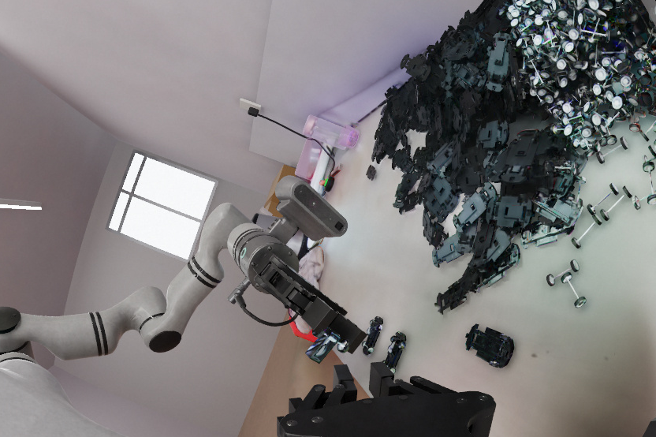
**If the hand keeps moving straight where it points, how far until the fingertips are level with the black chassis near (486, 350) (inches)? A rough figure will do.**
Approximately 3 in.

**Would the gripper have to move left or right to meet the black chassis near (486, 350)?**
Right!

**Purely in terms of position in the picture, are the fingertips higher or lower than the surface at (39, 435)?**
In the picture, the fingertips appear higher than the surface at (39, 435).

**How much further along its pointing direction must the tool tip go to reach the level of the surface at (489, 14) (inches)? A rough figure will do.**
4 in more.

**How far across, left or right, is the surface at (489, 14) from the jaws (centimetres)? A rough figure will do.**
Maybe 19 cm right.

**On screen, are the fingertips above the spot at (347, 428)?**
Yes.

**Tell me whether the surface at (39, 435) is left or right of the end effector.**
Should be left.

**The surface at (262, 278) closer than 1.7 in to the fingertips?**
no

